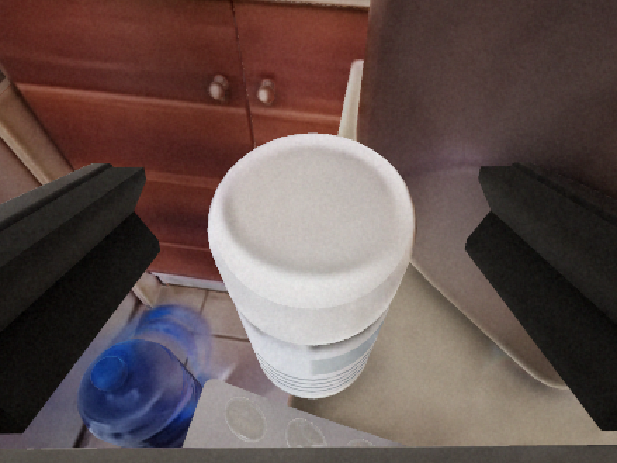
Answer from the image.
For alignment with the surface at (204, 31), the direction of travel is left.
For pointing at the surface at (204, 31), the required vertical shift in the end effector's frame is up.
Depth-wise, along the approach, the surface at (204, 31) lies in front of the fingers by 40 centimetres.
